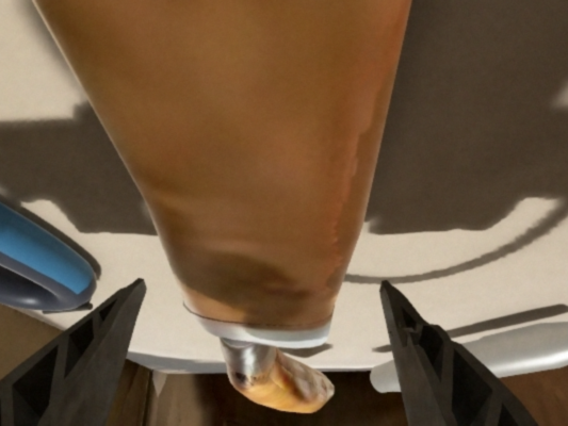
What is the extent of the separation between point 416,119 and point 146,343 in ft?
0.722

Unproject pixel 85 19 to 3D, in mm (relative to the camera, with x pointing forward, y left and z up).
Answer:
(41, 21, 20)

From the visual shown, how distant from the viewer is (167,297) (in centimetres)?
17.0

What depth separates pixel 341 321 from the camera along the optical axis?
20.1cm

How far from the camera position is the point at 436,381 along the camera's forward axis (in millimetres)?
78

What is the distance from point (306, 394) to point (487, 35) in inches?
7.92

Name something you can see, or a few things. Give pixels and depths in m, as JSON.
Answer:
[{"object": "light grey tube", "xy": [536, 351], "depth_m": 0.177}]

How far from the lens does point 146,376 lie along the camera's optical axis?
305 mm

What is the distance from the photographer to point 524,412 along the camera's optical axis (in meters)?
0.071

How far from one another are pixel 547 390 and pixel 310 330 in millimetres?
213

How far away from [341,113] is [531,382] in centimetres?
29.3

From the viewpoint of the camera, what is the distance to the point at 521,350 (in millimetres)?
181

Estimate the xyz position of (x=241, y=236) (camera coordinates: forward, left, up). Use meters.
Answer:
(0.074, 0.008, -0.005)

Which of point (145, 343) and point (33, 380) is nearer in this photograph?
point (33, 380)

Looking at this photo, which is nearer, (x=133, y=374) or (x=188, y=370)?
(x=133, y=374)

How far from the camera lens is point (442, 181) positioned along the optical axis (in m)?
0.098

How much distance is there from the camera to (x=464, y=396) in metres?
0.085

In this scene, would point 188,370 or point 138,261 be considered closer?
point 138,261
